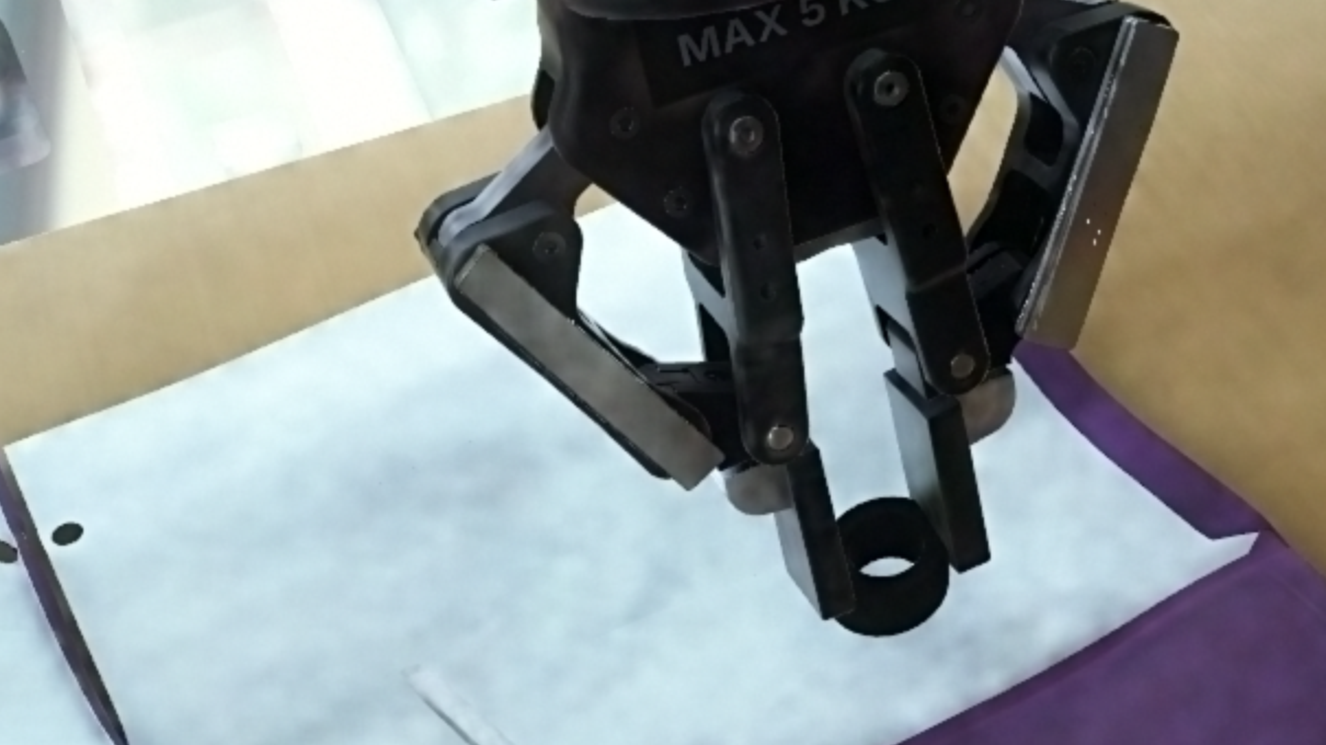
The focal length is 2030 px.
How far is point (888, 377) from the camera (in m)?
0.387
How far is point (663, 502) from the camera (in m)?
0.459
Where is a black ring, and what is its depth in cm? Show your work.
Position in the image: (888, 601)
Edges: (892, 497), (892, 634)
Apparent size = 634 - 497 = 137 px
Physical size ≈ 2.8 cm
Depth = focal length * physical size / apparent size = 2030 * 2.8 / 137 = 41.5 cm
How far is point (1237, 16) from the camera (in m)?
0.567
